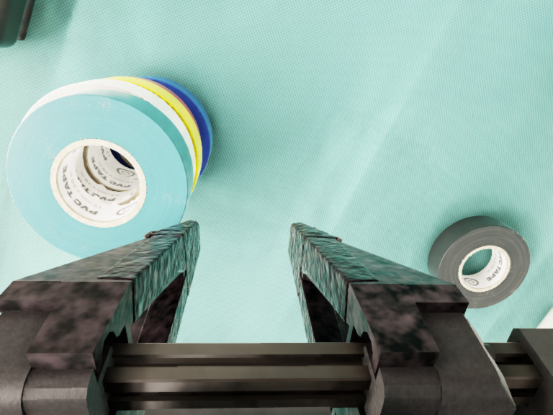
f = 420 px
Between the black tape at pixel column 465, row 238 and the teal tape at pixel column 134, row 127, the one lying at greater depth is the black tape.
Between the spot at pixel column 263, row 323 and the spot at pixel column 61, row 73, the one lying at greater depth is the spot at pixel column 263, row 323.
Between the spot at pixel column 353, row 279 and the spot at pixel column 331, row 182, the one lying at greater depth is the spot at pixel column 331, row 182.
